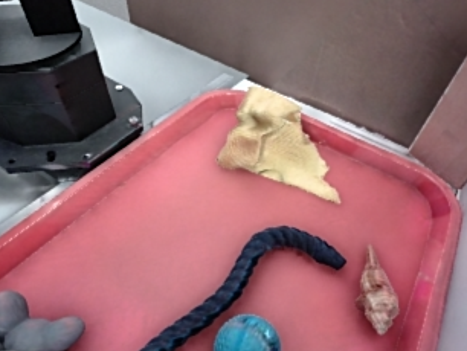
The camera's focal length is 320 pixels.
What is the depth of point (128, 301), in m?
0.230
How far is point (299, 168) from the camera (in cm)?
33.2
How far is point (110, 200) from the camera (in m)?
0.281
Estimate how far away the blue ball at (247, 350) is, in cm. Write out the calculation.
True size ≈ 3.9 cm
Edges: (213, 350), (280, 350)
Size in pixels = 280 - 213 = 67 px
Depth = focal length × true size / size in pixels = 320 × 3.9 / 67 = 18.6 cm
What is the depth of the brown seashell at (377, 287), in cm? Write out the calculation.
True size ≈ 2.7 cm
Edges: (355, 299), (389, 282)
Size in pixels = √((389 - 355)² + (299 - 282)²) = 38 px
Depth = focal length × true size / size in pixels = 320 × 2.7 / 38 = 22.7 cm
